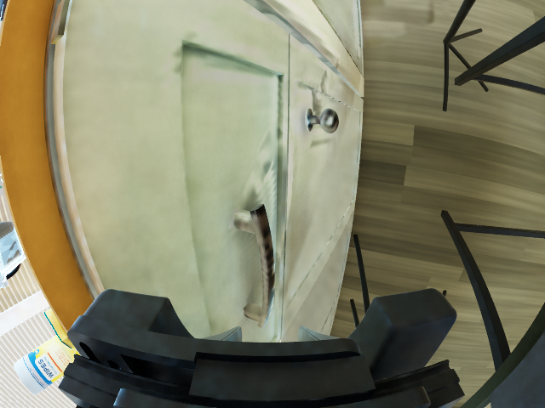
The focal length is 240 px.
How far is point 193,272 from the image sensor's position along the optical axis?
5.29 inches

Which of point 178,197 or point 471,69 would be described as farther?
point 471,69

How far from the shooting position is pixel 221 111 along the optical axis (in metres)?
0.141

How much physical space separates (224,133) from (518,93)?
3.409 feet

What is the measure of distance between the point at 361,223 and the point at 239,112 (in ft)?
2.840

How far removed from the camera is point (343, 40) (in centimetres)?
38.2

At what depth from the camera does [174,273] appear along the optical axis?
120 millimetres

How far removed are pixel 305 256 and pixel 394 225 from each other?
654 mm

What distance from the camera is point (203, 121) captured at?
0.128 metres

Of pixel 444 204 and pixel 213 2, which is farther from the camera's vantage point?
pixel 444 204

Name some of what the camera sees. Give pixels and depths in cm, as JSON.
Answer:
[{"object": "white cabinet door", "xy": [312, 84], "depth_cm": 26.9}]

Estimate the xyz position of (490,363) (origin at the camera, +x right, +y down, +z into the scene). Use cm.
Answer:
(128.3, 93.8, 74.5)

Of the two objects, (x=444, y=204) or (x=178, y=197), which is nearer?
(x=178, y=197)

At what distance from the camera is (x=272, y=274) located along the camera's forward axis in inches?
7.24

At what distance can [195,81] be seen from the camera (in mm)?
115

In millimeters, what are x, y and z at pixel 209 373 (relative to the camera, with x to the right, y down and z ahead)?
(-10, 27, 31)

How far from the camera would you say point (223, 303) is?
17.8 cm

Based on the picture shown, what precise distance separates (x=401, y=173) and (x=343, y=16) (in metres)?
0.601
